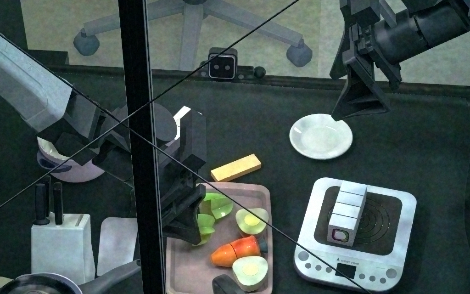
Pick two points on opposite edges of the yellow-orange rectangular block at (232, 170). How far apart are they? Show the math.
Actual size ≈ 7.7 cm
Edges: (213, 178), (258, 160)
Size in the image = √((258 − 213)² + (178 − 160)²) = 48 px
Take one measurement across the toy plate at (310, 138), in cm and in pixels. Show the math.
Actual size ≈ 9.9 cm
Edges: (289, 136), (352, 136)
Size in the image = 352 − 289 = 63 px
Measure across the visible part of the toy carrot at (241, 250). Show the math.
Actual size ≈ 8.2 cm
Edges: (211, 260), (266, 242)
Size in the image = √((266 − 211)² + (260 − 242)²) = 58 px
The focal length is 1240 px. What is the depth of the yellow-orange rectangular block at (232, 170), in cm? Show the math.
Distance = focal length × actual size ÷ size in the image = 1240 × 7.7 ÷ 48 = 198.9 cm
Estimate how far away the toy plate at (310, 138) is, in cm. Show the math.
Distance = focal length × actual size ÷ size in the image = 1240 × 9.9 ÷ 63 = 194.9 cm
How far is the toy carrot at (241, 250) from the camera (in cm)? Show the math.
Distance = focal length × actual size ÷ size in the image = 1240 × 8.2 ÷ 58 = 175.3 cm
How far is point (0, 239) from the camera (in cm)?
180.4
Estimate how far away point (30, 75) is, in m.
1.574
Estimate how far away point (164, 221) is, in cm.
169.5
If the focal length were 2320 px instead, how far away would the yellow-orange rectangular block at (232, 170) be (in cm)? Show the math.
Distance = focal length × actual size ÷ size in the image = 2320 × 7.7 ÷ 48 = 372.2 cm
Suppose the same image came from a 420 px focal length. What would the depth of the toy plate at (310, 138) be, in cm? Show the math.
Distance = focal length × actual size ÷ size in the image = 420 × 9.9 ÷ 63 = 66.0 cm
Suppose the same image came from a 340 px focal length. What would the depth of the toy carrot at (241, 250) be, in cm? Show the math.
Distance = focal length × actual size ÷ size in the image = 340 × 8.2 ÷ 58 = 48.1 cm
